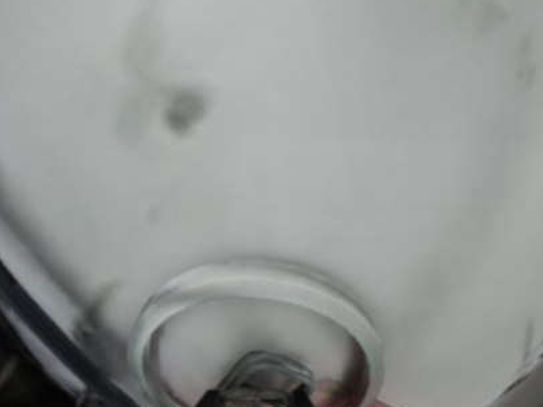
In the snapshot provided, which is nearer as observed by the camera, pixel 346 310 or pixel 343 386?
pixel 346 310

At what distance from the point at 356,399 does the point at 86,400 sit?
0.11 metres

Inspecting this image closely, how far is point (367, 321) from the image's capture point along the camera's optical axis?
0.07 meters

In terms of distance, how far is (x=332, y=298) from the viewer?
66 mm

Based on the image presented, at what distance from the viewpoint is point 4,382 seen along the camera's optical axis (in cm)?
7.2

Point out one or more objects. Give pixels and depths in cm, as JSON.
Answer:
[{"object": "small metal buckles", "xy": [262, 355], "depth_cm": 8.1}, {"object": "white tape roll", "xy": [265, 273], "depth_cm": 6.6}]

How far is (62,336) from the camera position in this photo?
0.07m

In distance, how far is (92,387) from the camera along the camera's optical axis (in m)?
0.07

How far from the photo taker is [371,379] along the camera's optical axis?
0.256ft

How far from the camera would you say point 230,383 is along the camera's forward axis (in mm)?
83

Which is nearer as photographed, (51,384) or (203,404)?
(203,404)

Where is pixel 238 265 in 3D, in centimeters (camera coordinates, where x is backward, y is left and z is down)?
(-6.8, 0.7, 1.4)

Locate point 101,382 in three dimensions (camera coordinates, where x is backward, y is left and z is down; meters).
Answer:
(-0.070, 0.047, 0.050)

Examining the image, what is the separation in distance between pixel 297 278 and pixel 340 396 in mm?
65

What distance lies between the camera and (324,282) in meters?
0.07

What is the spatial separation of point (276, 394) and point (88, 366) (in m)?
0.05

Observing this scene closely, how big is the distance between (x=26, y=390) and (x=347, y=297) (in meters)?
0.13

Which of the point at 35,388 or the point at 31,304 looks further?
the point at 35,388
